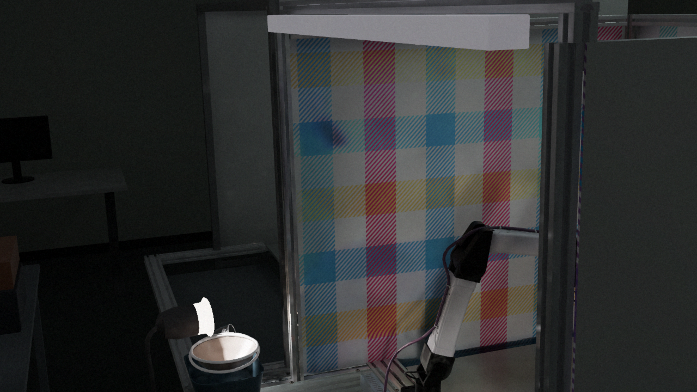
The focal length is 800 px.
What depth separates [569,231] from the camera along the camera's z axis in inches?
34.50

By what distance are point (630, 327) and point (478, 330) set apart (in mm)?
1447

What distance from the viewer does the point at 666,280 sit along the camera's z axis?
927mm

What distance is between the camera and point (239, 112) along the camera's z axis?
129.77 inches

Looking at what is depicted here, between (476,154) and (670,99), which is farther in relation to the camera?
(476,154)

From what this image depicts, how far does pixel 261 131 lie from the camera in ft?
10.964

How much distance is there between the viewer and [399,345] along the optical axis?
2276 mm

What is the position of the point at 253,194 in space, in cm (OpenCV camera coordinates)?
(-40.1, -0.8, 338.8)

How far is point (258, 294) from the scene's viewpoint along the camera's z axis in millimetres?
3046

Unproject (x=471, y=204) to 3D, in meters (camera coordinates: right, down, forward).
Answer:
(0.346, 0.024, 2.252)

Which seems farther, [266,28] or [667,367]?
[266,28]

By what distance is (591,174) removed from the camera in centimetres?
86.3

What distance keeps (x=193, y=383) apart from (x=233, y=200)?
143.5cm

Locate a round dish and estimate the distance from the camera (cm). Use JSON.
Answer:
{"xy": [207, 351], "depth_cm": 211.6}

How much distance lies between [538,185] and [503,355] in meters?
0.496

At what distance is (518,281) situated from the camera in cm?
235.7

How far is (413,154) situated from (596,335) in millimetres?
1285

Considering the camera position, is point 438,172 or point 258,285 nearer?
point 438,172
